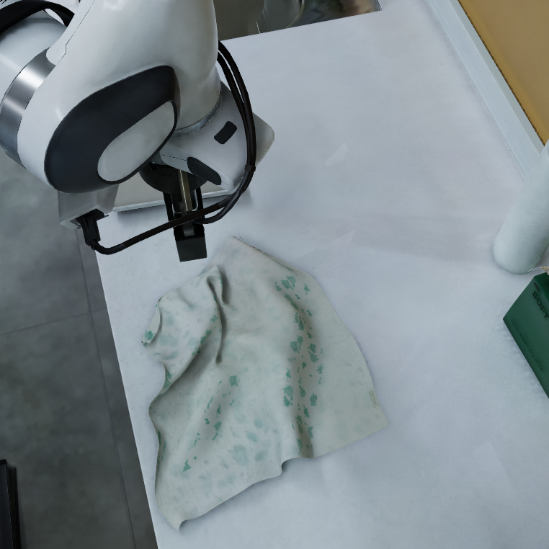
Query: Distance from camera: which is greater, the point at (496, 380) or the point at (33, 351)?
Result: the point at (33, 351)
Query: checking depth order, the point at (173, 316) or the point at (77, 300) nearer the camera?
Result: the point at (173, 316)
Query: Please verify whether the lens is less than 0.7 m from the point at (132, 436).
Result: no
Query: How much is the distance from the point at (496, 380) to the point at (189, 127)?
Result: roughly 0.526 m
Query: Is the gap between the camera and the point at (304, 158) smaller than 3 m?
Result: yes
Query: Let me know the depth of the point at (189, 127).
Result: roughly 0.564 m
